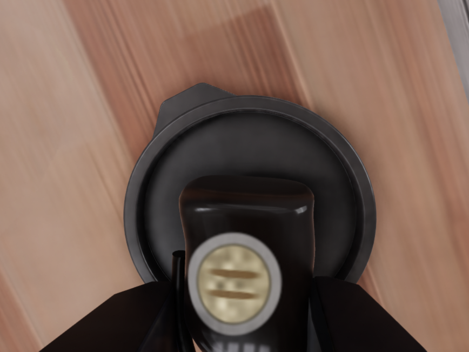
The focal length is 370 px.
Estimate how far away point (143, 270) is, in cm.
9.8
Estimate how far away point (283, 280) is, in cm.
6.9
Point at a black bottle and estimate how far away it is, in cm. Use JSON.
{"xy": [254, 227], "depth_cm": 6.9}
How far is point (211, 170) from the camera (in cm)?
9.8
